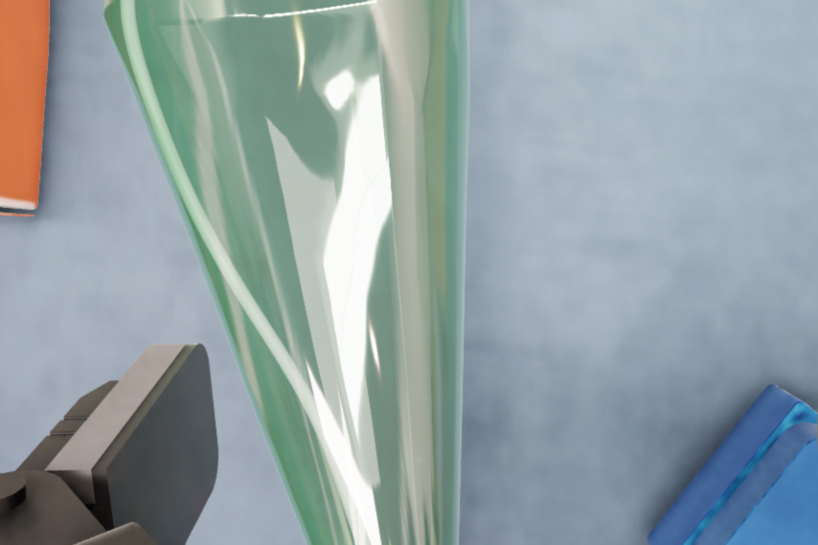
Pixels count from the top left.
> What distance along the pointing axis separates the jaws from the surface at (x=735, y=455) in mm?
Roughly 141 mm ahead of the tips.
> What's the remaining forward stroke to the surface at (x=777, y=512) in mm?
The surface at (x=777, y=512) is 102 mm ahead.
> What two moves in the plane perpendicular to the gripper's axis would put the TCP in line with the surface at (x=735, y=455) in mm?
67 mm to the right and 89 mm down to line up with the surface at (x=735, y=455).
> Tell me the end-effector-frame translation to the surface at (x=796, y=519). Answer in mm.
The hand-frame displacement from the fingertips to the surface at (x=796, y=519) is 74 mm to the right, 86 mm down and 101 mm forward.
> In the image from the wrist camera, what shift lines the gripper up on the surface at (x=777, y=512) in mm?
Roughly 69 mm to the right and 84 mm down.
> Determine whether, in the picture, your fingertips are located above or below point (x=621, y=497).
The fingertips appear above point (x=621, y=497) in the picture.
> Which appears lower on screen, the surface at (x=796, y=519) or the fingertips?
In the photo, the surface at (x=796, y=519) appears lower than the fingertips.
